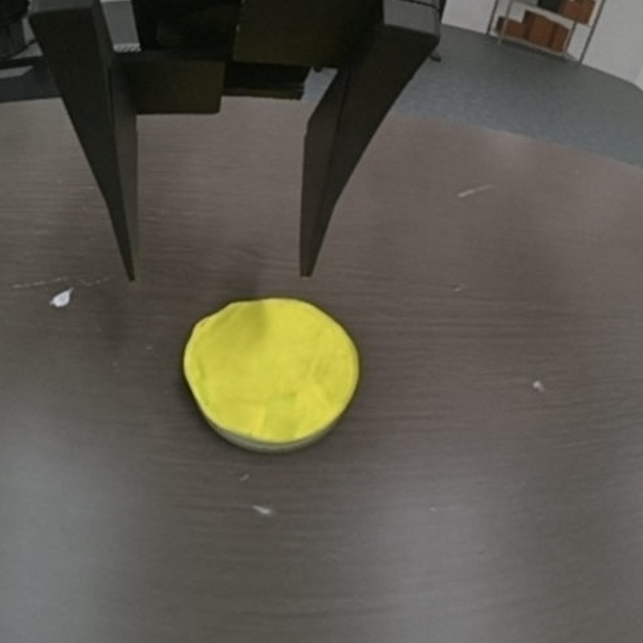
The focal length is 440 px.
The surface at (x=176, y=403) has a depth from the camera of 9.1 in.
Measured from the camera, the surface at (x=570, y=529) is 7.9 in away.
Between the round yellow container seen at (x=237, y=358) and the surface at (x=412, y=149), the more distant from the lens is the surface at (x=412, y=149).
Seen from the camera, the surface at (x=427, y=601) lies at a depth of 7.0 in.
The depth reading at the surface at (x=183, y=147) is 15.2 in.
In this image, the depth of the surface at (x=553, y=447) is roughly 9.2 in.
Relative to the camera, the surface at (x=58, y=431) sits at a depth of 8.3 in.
